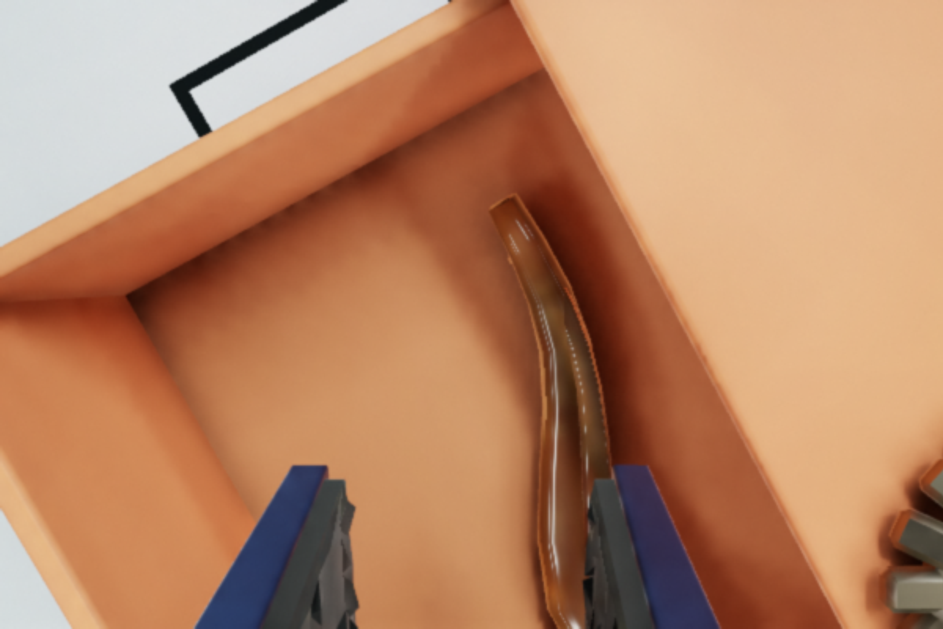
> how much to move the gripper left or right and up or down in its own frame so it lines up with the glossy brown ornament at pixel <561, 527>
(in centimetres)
The gripper should go 1.6 cm right and 4.0 cm down.
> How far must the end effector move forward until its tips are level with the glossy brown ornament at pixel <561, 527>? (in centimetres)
Looks like 6.9 cm.
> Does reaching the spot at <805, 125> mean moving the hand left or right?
Right for the spot at <805, 125>.
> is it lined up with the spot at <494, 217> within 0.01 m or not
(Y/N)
N
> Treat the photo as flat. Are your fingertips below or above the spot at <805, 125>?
In the photo, the fingertips are below the spot at <805, 125>.
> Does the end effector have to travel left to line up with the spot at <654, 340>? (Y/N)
N
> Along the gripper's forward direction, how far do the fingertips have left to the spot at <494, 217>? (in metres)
About 0.083 m.
